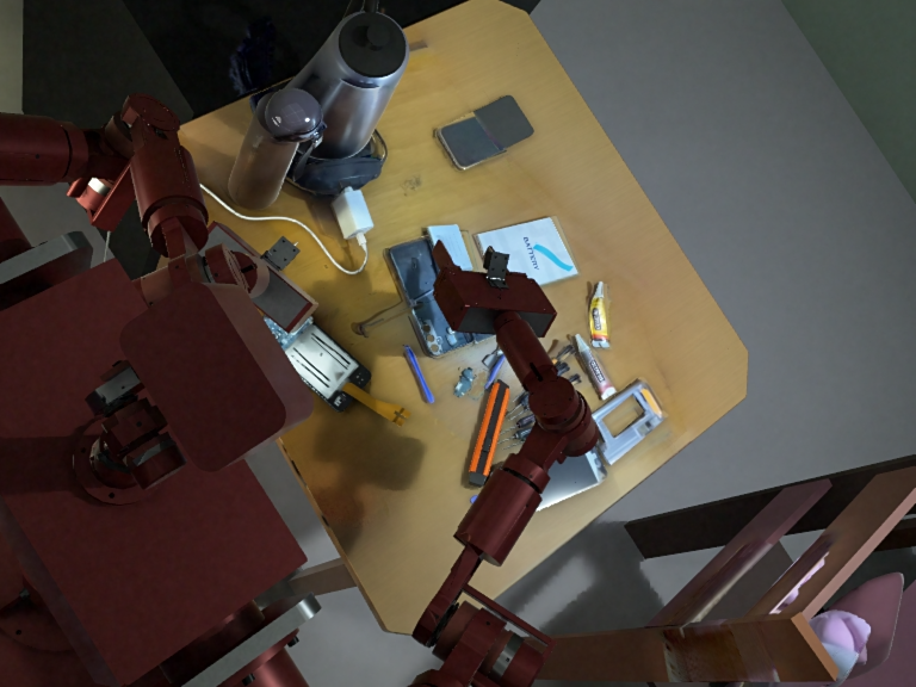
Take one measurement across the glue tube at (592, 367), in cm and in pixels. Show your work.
True span ≈ 7.7 cm
Edges: (583, 352), (610, 395)
Span in pixels = sqrt((610 - 583)^2 + (395 - 352)^2) = 51 px
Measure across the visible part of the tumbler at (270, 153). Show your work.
True span ≈ 6.5 cm
Edges: (242, 142), (290, 162)
Span in pixels = sqrt((290 - 242)^2 + (162 - 142)^2) = 52 px
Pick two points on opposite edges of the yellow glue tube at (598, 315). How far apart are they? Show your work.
True span ≈ 7.9 cm
Edges: (597, 297), (600, 348)
Span in pixels = sqrt((600 - 597)^2 + (348 - 297)^2) = 51 px
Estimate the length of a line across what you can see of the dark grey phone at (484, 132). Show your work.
True span ≈ 7.5 cm
Edges: (473, 111), (495, 153)
Span in pixels = sqrt((495 - 473)^2 + (153 - 111)^2) = 47 px
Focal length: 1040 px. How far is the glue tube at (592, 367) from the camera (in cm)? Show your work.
Depth = focal length * true span / span in pixels = 1040 * 7.7 / 51 = 157.0 cm
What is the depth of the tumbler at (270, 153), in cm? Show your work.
Depth = focal length * true span / span in pixels = 1040 * 6.5 / 52 = 130.0 cm
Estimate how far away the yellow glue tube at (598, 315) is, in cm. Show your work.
Depth = focal length * true span / span in pixels = 1040 * 7.9 / 51 = 161.1 cm
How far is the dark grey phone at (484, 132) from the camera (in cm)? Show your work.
Depth = focal length * true span / span in pixels = 1040 * 7.5 / 47 = 166.0 cm
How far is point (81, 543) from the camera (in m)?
0.76
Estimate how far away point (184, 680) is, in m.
0.80
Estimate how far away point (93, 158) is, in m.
1.13
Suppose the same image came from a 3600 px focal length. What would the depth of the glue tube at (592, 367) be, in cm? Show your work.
Depth = focal length * true span / span in pixels = 3600 * 7.7 / 51 = 543.5 cm
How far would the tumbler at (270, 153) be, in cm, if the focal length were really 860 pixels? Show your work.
Depth = focal length * true span / span in pixels = 860 * 6.5 / 52 = 107.5 cm
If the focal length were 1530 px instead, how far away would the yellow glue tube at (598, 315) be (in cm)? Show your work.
Depth = focal length * true span / span in pixels = 1530 * 7.9 / 51 = 237.0 cm
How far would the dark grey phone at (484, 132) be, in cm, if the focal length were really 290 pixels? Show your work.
Depth = focal length * true span / span in pixels = 290 * 7.5 / 47 = 46.3 cm
